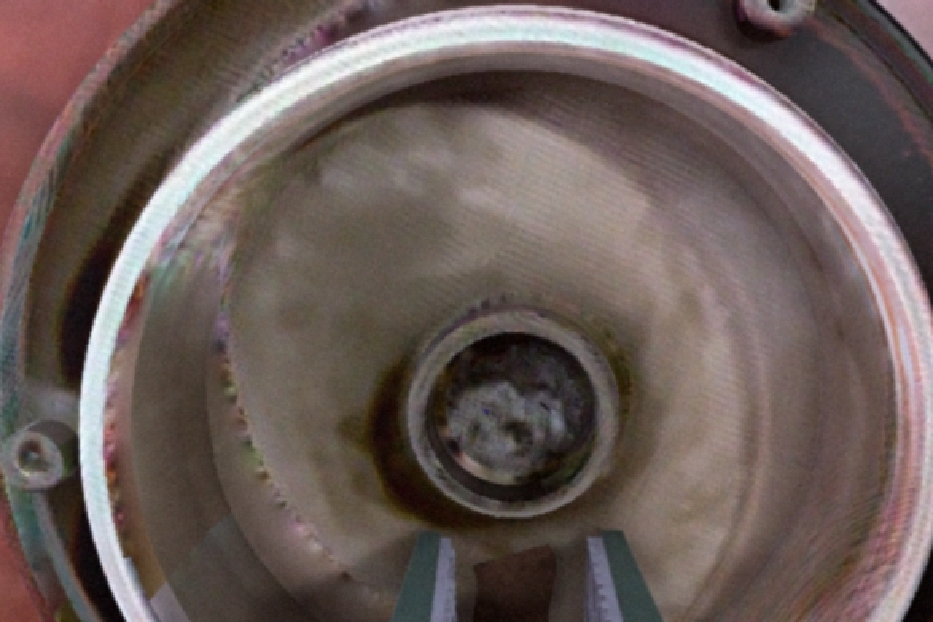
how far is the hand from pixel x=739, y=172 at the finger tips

9.7 cm

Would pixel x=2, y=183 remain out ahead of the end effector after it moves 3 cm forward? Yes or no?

no

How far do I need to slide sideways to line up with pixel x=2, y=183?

left 10.7 cm

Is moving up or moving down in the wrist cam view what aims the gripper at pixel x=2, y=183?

up

